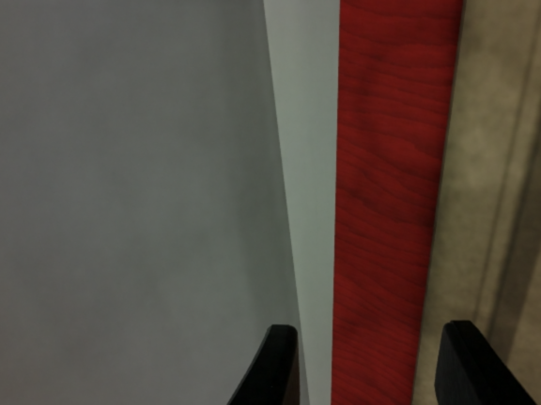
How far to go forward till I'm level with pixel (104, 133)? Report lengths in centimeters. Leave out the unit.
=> 10.1
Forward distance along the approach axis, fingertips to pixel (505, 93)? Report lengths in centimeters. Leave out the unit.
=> 1.3
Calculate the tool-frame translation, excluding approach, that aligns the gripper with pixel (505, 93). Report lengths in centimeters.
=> right 2.6 / up 6.0
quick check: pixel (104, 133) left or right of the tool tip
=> left
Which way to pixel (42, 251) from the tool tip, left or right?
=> left
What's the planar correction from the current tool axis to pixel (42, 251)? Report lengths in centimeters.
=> left 12.2 / down 1.5
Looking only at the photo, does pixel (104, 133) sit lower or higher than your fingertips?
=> higher
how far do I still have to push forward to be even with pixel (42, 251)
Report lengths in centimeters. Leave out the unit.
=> 6.8
